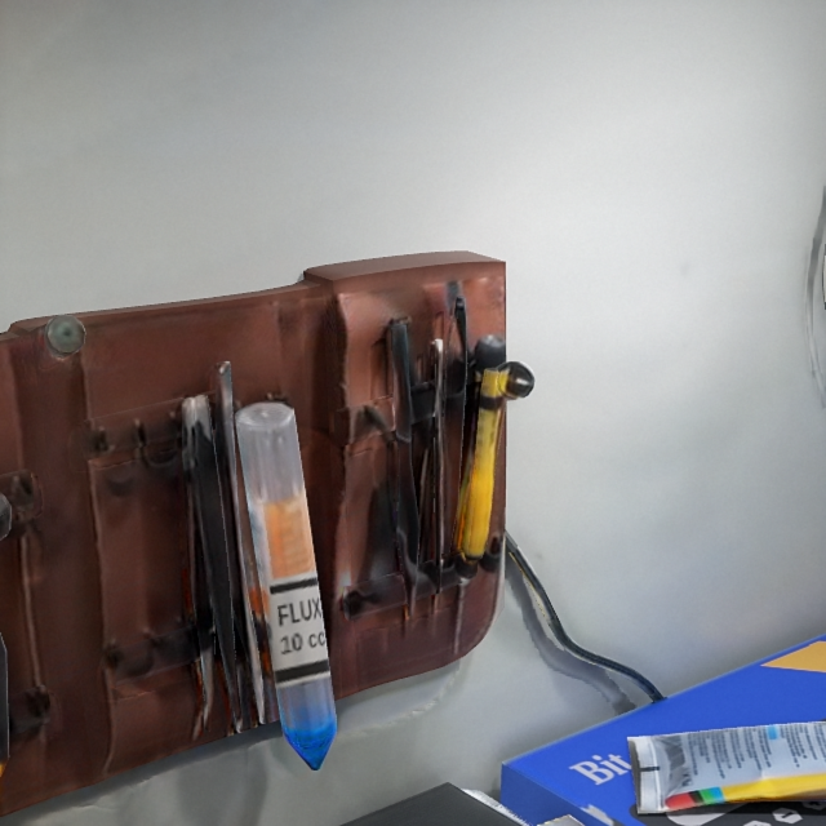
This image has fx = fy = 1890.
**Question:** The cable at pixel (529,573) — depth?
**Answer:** About 706 mm

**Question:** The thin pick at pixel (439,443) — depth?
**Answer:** About 634 mm

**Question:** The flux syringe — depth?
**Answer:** About 595 mm

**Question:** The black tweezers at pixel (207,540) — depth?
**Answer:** About 586 mm

